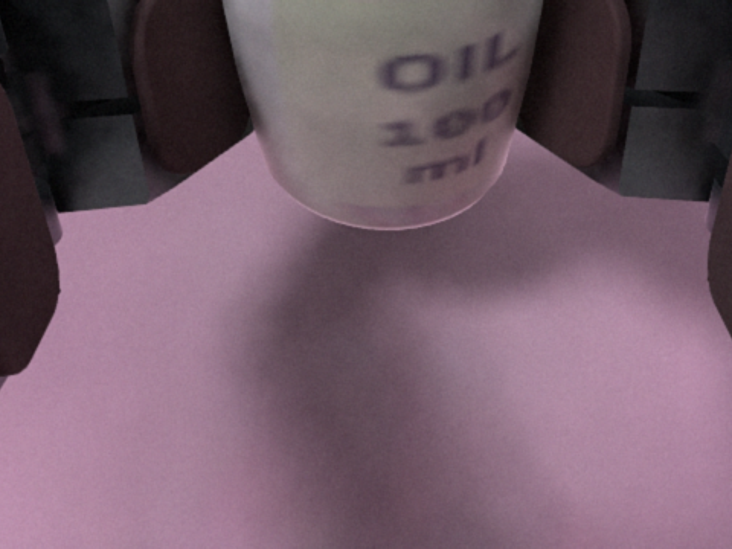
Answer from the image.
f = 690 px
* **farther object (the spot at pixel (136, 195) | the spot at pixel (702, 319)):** the spot at pixel (702, 319)
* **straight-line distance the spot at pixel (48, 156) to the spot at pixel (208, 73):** 30 mm
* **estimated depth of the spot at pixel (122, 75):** 105 mm
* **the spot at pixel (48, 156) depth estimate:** 107 mm
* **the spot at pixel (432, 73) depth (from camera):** 105 mm
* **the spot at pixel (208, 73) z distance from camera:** 121 mm
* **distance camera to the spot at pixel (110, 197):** 114 mm
